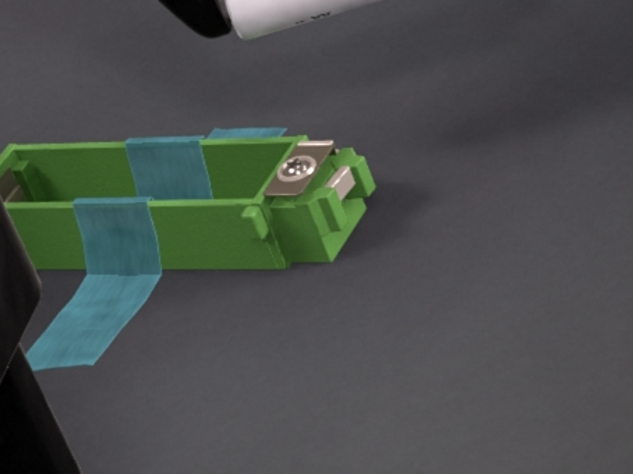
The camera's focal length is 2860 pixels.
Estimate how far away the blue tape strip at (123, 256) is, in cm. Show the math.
Real size ≈ 1.7 cm
Edge pixels: (79, 227), (158, 280)
Apparent size = √((158 − 79)² + (280 − 227)²) = 95 px
Distance from the camera = focal length × real size / apparent size = 2860 × 1.7 / 95 = 51.2 cm
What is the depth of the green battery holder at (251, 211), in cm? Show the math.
Real size ≈ 3.6 cm
Edge pixels: (147, 207), (362, 199)
Apparent size = √((362 − 147)² + (207 − 199)²) = 215 px
Distance from the camera = focal length × real size / apparent size = 2860 × 3.6 / 215 = 47.9 cm
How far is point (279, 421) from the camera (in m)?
0.445
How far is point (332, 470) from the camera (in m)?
0.430
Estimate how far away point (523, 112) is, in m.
0.497
